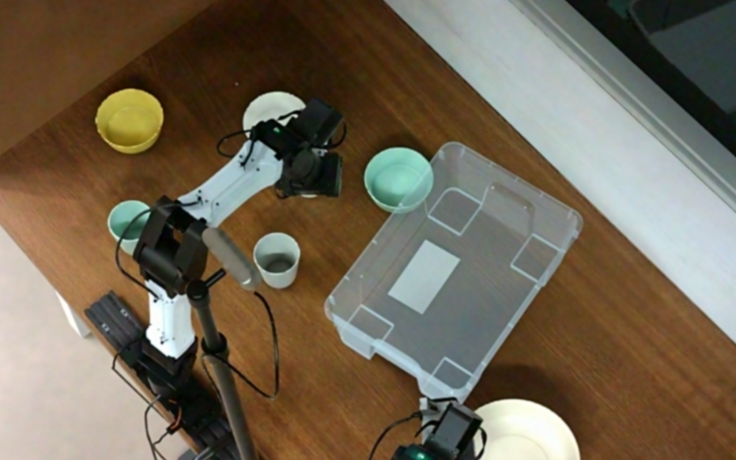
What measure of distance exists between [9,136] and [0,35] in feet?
0.98

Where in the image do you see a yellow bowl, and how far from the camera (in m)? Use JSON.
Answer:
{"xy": [129, 113], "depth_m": 3.091}

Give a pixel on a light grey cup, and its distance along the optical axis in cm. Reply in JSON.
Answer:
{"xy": [269, 251], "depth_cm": 293.5}

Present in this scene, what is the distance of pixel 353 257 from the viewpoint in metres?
2.97

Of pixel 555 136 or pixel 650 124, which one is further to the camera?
pixel 555 136

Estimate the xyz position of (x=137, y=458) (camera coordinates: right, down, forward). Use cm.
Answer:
(-48.1, 47.7, 358.7)

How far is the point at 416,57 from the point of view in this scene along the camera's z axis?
10.297ft

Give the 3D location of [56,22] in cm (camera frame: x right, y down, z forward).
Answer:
(-52.0, -34.6, 287.2)

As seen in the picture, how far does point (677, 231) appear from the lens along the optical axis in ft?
9.19

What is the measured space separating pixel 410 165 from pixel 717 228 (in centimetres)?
59.7

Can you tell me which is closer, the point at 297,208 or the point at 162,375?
the point at 162,375

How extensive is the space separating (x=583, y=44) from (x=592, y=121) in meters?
0.16

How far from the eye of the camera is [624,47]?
2667 millimetres

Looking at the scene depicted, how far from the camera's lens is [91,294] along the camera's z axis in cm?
294.2

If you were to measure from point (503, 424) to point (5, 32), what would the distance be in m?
1.02

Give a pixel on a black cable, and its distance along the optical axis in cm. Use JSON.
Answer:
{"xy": [277, 376], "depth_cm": 195.9}

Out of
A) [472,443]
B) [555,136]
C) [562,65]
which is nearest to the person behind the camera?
[472,443]

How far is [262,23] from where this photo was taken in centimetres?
317.4

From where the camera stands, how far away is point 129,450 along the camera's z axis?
3595 millimetres

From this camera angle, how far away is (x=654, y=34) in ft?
8.42

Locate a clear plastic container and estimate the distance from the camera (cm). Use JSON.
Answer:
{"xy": [460, 265], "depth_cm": 294.8}
